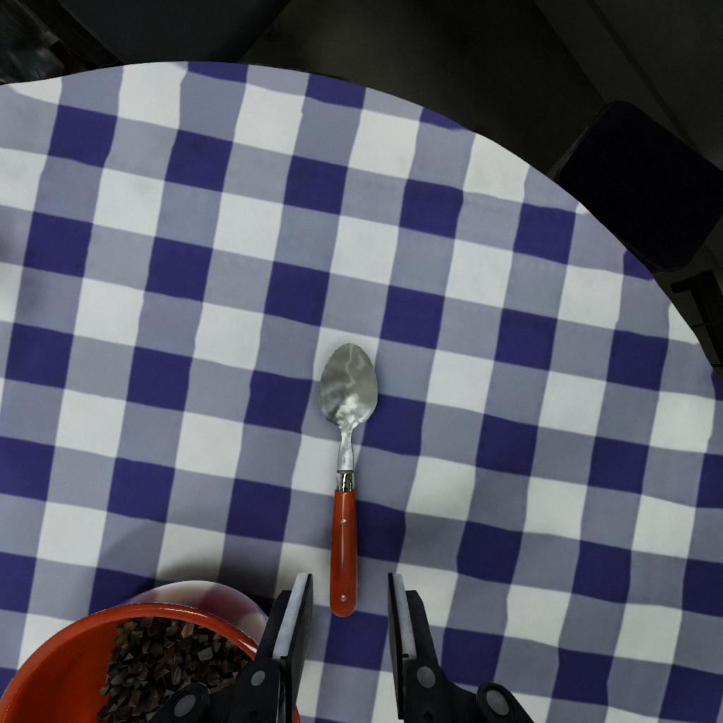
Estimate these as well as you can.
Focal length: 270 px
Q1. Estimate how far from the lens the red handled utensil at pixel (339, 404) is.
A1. approx. 7.7 inches

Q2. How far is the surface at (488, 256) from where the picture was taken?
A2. approx. 8.0 inches

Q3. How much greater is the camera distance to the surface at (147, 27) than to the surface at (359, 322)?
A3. approx. 9.7 inches

